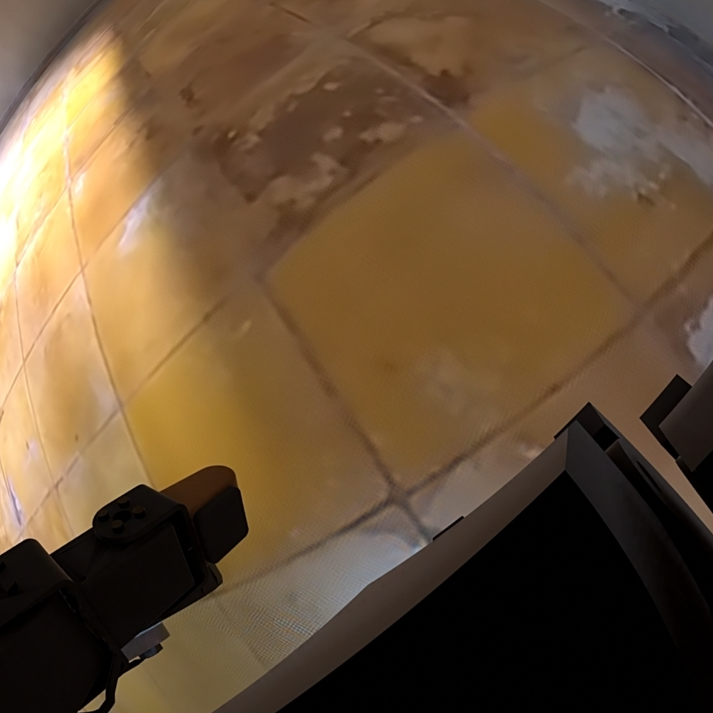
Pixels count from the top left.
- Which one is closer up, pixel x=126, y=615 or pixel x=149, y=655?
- Pixel x=126, y=615
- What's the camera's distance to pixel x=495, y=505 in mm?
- 21 mm
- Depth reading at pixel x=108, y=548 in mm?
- 78 mm
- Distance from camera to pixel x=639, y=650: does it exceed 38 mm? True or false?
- False
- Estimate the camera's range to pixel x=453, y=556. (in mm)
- 17 mm
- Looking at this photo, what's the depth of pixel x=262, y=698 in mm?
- 13 mm
